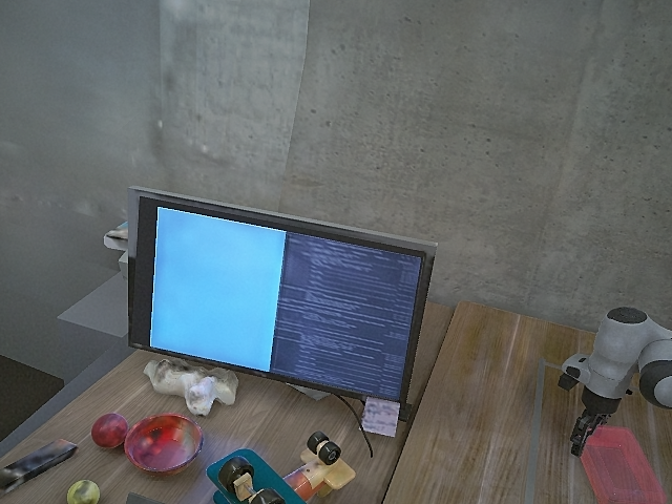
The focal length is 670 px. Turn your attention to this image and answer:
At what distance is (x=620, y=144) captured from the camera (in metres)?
1.674

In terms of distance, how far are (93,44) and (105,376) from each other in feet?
3.576

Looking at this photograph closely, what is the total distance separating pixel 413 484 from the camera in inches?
51.88

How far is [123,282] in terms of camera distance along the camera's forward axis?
2.200 m

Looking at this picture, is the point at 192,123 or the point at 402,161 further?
the point at 192,123

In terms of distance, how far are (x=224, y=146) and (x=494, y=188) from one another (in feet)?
2.700

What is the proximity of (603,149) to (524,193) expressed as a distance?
226 millimetres

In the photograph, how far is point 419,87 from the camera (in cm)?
178.4

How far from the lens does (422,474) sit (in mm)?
1345

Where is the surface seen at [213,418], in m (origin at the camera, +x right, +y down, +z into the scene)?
(-0.272, 0.371, 1.483)

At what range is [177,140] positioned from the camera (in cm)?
210.4

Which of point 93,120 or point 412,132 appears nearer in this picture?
point 412,132

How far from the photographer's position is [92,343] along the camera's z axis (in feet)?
6.525

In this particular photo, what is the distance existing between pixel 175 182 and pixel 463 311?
100.7 cm

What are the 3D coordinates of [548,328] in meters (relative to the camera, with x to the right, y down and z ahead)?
(0.603, 0.216, 1.888)

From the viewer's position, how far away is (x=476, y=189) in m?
1.842

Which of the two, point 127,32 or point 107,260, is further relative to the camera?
point 107,260
